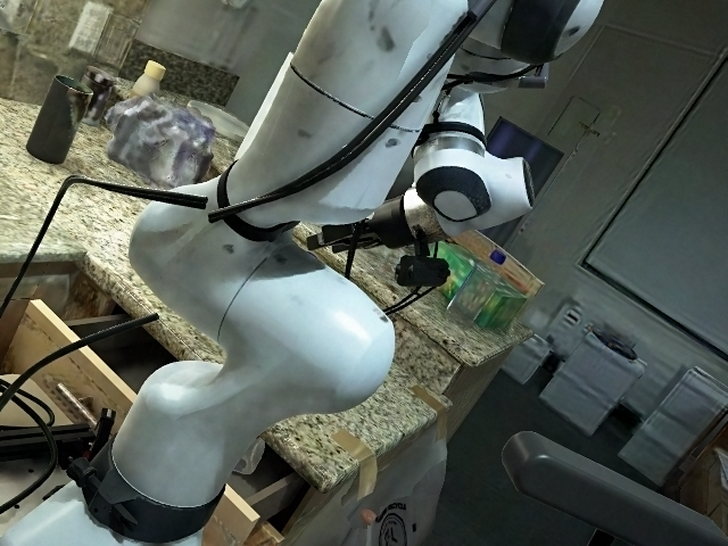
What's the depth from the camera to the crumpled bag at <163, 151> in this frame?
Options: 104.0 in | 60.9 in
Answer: 60.9 in
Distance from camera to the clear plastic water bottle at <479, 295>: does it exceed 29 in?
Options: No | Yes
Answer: Yes
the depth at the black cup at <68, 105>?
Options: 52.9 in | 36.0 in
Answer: 52.9 in
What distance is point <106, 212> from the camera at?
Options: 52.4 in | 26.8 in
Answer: 52.4 in
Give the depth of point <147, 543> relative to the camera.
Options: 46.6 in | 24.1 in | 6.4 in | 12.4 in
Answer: 24.1 in
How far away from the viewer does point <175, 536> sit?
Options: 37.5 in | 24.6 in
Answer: 24.6 in
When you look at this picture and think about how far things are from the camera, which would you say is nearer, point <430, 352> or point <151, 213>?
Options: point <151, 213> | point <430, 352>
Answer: point <151, 213>
